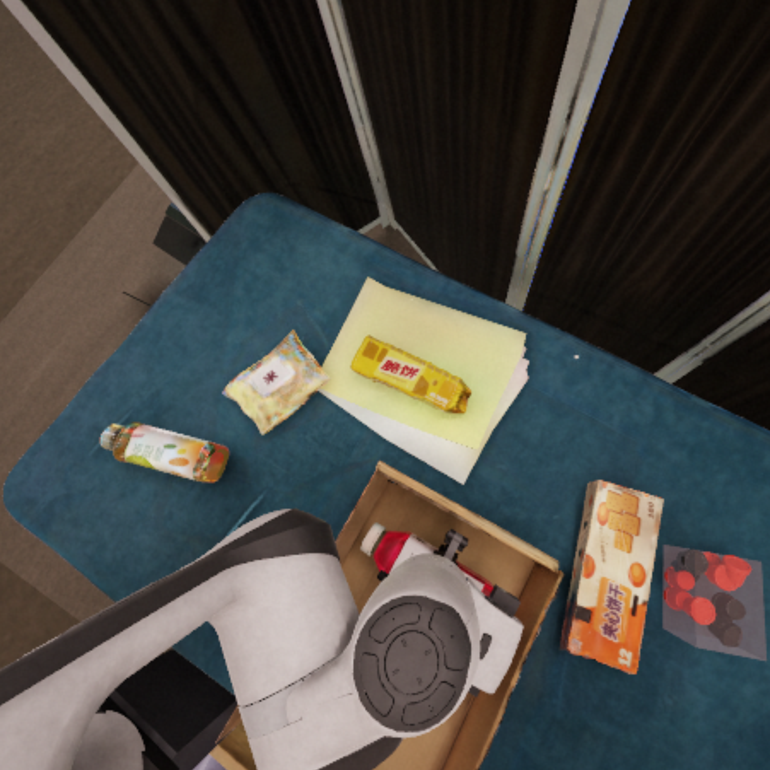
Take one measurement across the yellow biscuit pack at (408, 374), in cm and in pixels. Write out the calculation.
Physical size ~ 18.7 cm
Opposite edges: (356, 352), (467, 400)
Apparent size = sqrt((467 - 356)**2 + (400 - 352)**2) = 121 px
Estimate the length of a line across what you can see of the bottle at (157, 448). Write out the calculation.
Physical size ~ 18.7 cm
Opposite edges: (102, 434), (225, 466)
Apparent size = sqrt((225 - 102)**2 + (466 - 434)**2) = 127 px
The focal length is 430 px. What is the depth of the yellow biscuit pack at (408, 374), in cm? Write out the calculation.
Depth = focal length * physical size / apparent size = 430 * 18.7 / 121 = 66.5 cm
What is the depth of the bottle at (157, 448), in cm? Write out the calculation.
Depth = focal length * physical size / apparent size = 430 * 18.7 / 127 = 63.3 cm
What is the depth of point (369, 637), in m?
0.256
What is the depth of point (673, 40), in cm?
42.6
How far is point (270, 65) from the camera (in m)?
0.805
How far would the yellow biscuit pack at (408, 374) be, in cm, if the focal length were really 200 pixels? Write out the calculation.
Depth = focal length * physical size / apparent size = 200 * 18.7 / 121 = 30.9 cm
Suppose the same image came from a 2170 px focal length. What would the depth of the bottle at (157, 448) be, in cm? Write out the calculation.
Depth = focal length * physical size / apparent size = 2170 * 18.7 / 127 = 319.5 cm
